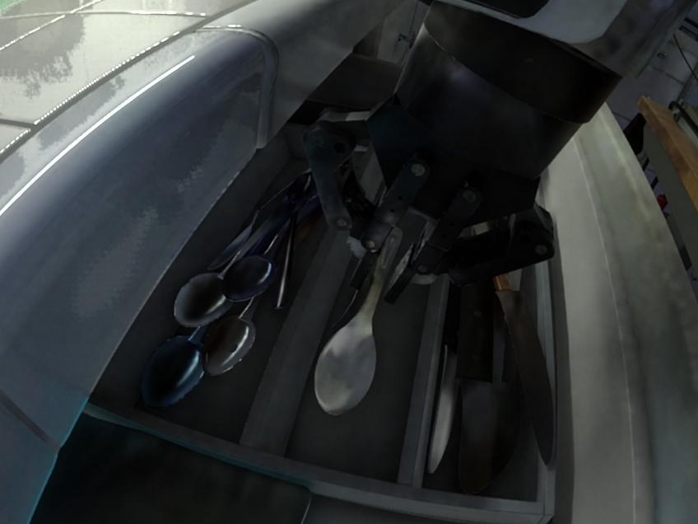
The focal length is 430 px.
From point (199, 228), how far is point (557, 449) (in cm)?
28.4

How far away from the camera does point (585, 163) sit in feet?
1.181

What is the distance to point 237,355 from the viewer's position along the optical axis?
0.845 ft

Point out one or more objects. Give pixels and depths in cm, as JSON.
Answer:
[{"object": "spoon", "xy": [347, 382], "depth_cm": 22.3}, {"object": "knife", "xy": [527, 368], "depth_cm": 23.7}]

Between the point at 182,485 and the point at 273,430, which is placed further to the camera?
the point at 273,430

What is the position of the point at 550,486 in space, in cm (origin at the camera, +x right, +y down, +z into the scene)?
(10.3, 11.5, 18.5)

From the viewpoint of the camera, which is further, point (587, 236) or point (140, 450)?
point (587, 236)

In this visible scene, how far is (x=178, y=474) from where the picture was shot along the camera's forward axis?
0.178 meters

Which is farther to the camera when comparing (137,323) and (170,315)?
(170,315)

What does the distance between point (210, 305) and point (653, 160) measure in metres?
0.711

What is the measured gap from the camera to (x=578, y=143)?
15.34 inches

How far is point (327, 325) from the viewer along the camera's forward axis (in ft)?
0.919

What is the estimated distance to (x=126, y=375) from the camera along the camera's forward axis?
0.222 m

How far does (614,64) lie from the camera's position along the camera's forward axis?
0.346 ft

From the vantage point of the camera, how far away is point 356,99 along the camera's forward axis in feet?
1.578

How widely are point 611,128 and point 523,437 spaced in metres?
0.280

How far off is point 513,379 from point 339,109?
19.5cm

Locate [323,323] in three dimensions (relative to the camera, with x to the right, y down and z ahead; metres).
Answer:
(-0.017, 0.039, 0.274)
